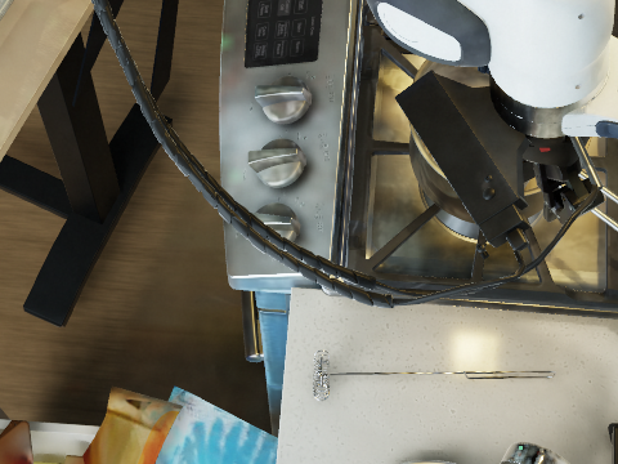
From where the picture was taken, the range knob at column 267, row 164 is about 1.41 m away.
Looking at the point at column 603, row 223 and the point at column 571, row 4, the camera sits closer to the point at column 571, row 4.
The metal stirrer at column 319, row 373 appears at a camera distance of 1.34 m.
